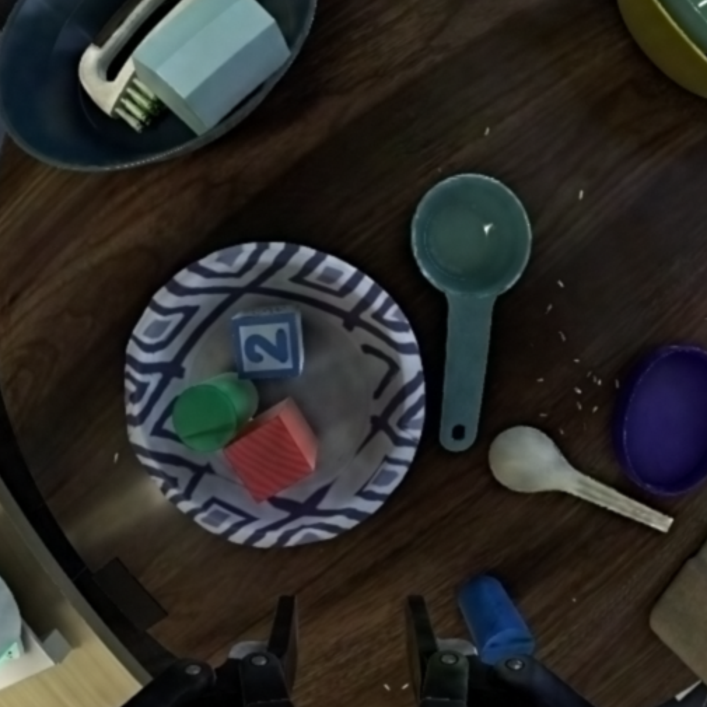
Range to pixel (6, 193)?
0.255 meters.
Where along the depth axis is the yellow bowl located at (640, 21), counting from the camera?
0.229 meters.
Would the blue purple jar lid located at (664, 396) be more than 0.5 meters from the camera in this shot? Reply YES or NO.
NO.
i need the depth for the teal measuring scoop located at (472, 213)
0.257 meters.
